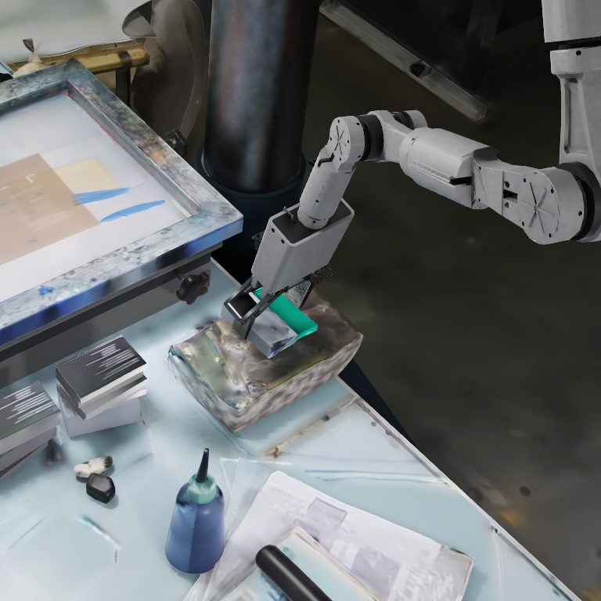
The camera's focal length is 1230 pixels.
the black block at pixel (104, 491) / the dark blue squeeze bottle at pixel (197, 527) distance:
15 cm
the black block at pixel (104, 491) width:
3 cm
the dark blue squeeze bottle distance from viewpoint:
128 cm
